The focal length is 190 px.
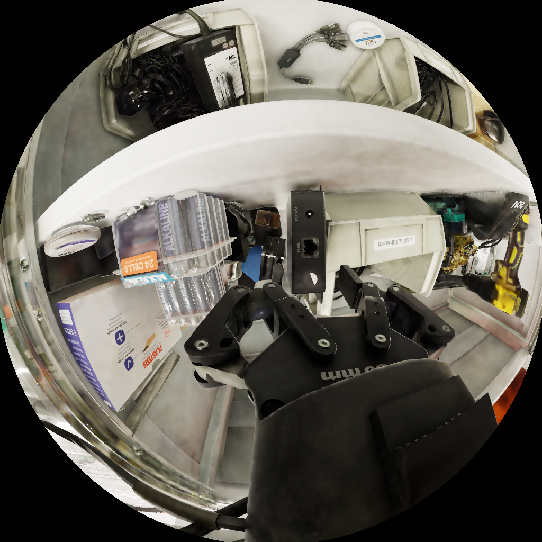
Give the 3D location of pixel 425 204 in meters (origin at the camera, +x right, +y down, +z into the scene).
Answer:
(0.226, -0.097, 0.199)

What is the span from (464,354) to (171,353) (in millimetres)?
718

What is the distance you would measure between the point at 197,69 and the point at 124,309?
272mm

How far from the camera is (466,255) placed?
0.246 meters

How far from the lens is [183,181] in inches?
3.17

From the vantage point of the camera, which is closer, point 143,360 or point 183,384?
point 143,360

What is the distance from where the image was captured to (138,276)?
0.332 ft

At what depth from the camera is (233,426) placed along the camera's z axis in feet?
1.013

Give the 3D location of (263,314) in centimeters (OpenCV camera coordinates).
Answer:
(-0.5, 2.8, 11.8)

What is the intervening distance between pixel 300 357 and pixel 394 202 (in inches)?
9.24

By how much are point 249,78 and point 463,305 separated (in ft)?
2.897

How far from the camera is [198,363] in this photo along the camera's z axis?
6.9 centimetres

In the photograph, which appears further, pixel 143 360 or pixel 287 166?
pixel 143 360

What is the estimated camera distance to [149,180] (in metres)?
0.063

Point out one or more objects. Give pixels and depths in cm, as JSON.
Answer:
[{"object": "black charger", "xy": [472, 214], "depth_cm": 16.7}, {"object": "battery pack", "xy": [195, 227], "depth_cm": 9.9}]

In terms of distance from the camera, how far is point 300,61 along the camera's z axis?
211 mm

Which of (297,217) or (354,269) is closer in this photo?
(297,217)

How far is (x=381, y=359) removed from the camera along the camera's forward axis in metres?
0.062
